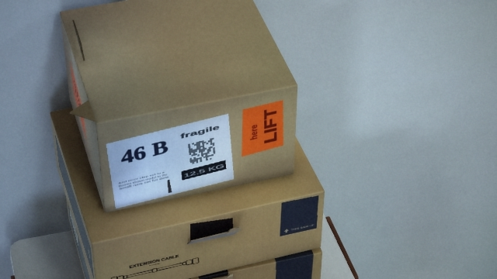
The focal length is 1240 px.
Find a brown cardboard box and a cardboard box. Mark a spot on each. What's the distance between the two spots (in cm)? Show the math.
Brown cardboard box: pixel (112, 240), depth ≈ 156.5 cm
Cardboard box: pixel (214, 116), depth ≈ 154.2 cm
Difference across the image ≈ 20.3 cm
Depth difference = 156.5 - 154.2 = 2.3 cm
Distance = sqrt(difference across the image^2 + depth difference^2) = sqrt(20.3^2 + 2.3^2) = 20.4 cm
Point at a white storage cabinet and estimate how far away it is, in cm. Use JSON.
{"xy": [342, 250], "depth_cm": 184.5}
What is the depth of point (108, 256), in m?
1.582
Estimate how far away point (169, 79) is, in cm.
155.5
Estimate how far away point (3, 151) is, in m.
1.792
